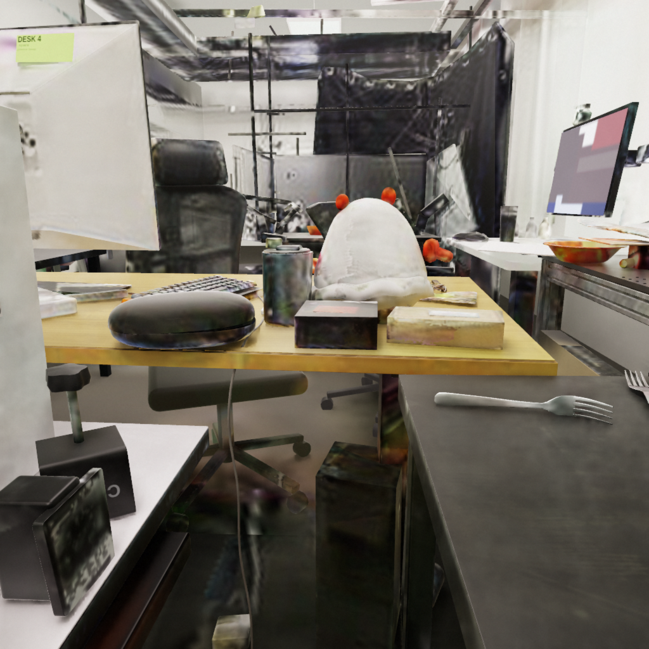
(1) Say the depth of the white dome at (359, 267). (Unit: cm) Tell me briefly.
Solution: About 81.9 centimeters from the camera.
(2) How far back from the lens is the spot at pixel (575, 353), in cm? Tell me briefly.
Solution: 106.8 centimeters.
(3) From this vantage point, how far off is the tall black box at (350, 481), in cm? Tell me briefly.
Solution: Somewhere near 102.8 centimeters.
(4) Farther one, the spot at pixel (552, 548) or the black clamp at (74, 449)? Answer in a sentence.
Solution: It would be the black clamp at (74, 449).
(5) Distance of the white dome at (359, 267) relative to the small box at (404, 331), in cm? Answer in a sentence.
Solution: I get 14.1 centimeters.
(6) How far from the camera would you say the small box at (404, 331) is, in cm? Answer in a sentence.
Solution: The small box at (404, 331) sits about 74.0 centimeters away.
(7) Which one's further back, the spot at pixel (116, 172) or the spot at pixel (528, 540)? Answer in a sentence.
Solution: The spot at pixel (116, 172) sits farther back.
(8) The spot at pixel (194, 623) or the spot at pixel (253, 318), which one's closer? Answer in a sentence.
Solution: The spot at pixel (253, 318) is nearer the lens.
